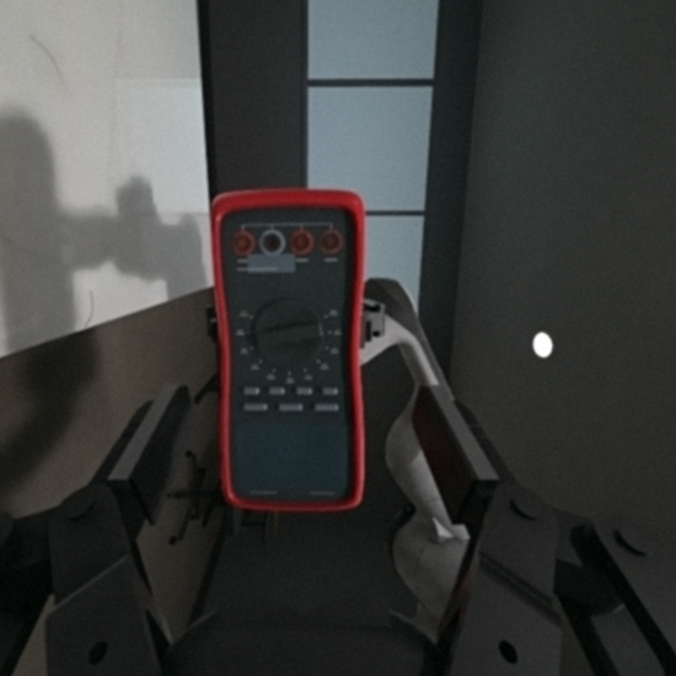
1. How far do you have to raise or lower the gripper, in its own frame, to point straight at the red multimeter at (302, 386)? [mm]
The TCP, moving up or down in the gripper's own frame to center on the red multimeter at (302, 386), needs to go 37 mm down.
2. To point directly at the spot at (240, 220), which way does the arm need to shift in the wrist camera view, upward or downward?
To point straight at the spot at (240, 220), the robot's hand shifts in its camera picture up.
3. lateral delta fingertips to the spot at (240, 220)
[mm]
Seen from the wrist camera, the spot at (240, 220) is offset from the fingertips by 34 mm to the left.
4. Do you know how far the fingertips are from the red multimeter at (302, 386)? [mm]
Right now, the red multimeter is 56 mm from the gripper tips.
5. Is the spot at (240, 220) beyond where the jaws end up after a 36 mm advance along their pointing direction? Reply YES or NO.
YES.
